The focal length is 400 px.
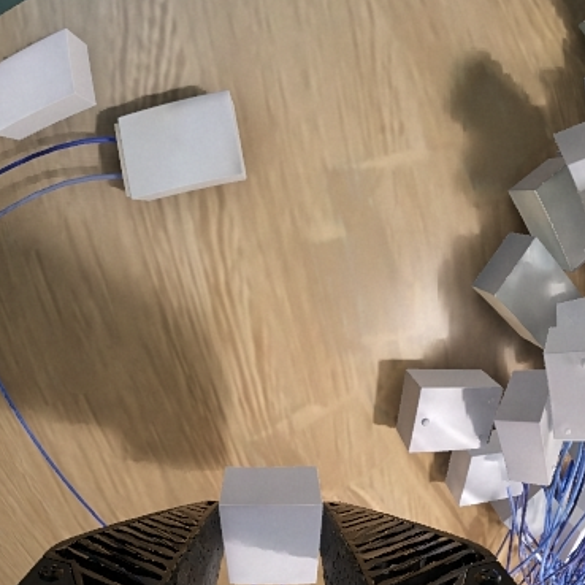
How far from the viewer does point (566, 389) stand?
9.2 centimetres

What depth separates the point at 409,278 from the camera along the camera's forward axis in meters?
0.128

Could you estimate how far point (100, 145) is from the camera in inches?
4.47

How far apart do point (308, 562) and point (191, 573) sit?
1.62 inches

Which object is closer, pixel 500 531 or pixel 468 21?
pixel 468 21

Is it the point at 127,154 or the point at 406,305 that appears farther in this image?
the point at 406,305

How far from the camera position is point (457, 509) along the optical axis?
0.150 meters

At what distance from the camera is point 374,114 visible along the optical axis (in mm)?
117

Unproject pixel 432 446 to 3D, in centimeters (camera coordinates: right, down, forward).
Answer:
(4.9, 5.1, 12.2)

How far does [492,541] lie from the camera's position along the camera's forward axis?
0.157 metres

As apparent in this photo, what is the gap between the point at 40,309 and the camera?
12.2 centimetres

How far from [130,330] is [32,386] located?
0.168 ft

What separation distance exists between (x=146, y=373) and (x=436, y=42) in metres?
0.153

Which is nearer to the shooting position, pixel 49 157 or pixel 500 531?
pixel 49 157

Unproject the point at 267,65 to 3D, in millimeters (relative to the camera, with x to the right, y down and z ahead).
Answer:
(-7, -72, 112)

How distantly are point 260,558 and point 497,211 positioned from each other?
13.2 centimetres

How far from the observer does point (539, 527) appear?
5.39 inches
